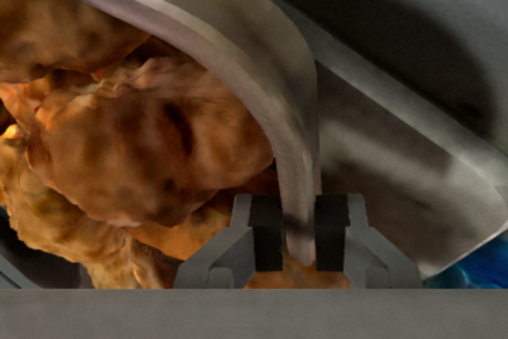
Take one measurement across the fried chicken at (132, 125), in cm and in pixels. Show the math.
Real span ≈ 4.8 cm
Opposite edges: (102, 78), (188, 214)
Span in the image = √((188 - 102)² + (214 - 78)²) = 161 px
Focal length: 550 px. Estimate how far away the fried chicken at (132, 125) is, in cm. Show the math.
Distance from the camera = focal length × real span / span in the image = 550 × 4.8 / 161 = 16.4 cm
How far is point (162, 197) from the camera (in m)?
0.163
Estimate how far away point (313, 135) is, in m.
0.177
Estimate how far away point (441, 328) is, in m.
0.112
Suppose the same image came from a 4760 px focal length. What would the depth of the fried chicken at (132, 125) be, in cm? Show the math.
Distance from the camera = focal length × real span / span in the image = 4760 × 4.8 / 161 = 141.9 cm
